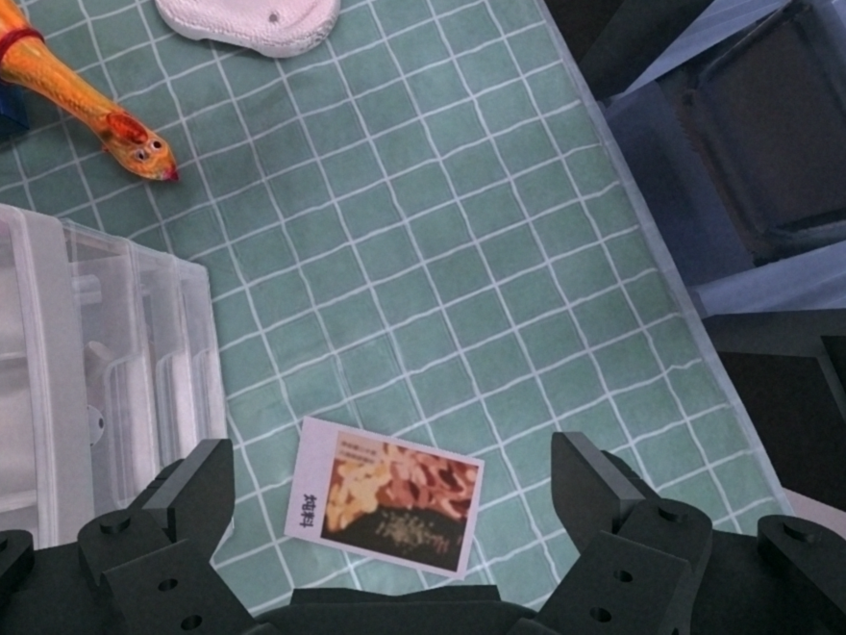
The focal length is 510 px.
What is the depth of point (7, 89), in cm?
42.4
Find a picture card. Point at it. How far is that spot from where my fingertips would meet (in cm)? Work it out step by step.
Where the fingertips would meet: pixel (392, 459), depth ≈ 14.4 cm
Picture card: pixel (414, 516), depth ≈ 39.8 cm
Ahead = object depth - fingertip depth = 39.8 - 14.4 = 25.4 cm
Right of the fingertips ≈ 2.1 cm
Down from the fingertips ≈ 13.9 cm
Total distance = √(ahead² + right² + down²) = √(25.4² + 2.1² + 13.9²) = 29.0 cm
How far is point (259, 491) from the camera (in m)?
0.404
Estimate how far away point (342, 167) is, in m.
0.437
